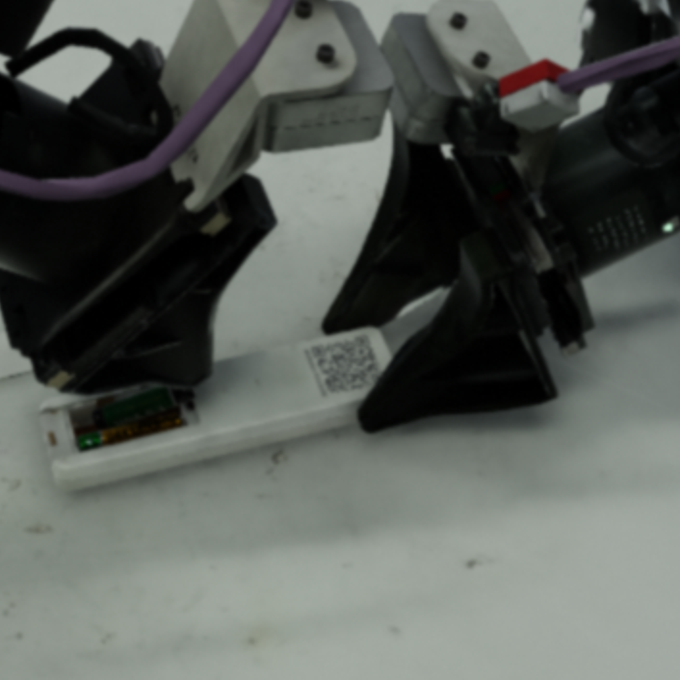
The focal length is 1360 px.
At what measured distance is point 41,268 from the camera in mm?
427

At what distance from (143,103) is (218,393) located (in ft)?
0.52

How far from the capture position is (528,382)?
562 millimetres

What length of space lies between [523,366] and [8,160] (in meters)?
0.23

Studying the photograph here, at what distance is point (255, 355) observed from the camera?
57.6 centimetres

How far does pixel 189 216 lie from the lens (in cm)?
42.3

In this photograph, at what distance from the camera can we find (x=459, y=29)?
46.5 centimetres

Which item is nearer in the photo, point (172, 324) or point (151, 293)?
point (151, 293)

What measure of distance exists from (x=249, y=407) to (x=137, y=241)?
0.15 m

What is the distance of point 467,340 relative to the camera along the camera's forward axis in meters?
0.51

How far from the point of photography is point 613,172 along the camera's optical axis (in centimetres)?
51.0

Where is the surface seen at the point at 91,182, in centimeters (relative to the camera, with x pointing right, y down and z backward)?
(-6.6, -4.2, -36.0)

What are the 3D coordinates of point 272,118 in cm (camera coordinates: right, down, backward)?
(-2.0, -6.5, -40.0)

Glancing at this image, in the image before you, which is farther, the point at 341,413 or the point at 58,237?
the point at 341,413

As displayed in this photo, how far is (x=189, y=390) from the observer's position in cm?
55.2

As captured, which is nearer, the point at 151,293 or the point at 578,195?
the point at 151,293

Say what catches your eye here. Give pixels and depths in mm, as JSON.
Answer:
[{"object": "green battery", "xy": [135, 403], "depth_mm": 552}]

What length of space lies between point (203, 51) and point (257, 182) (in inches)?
1.90
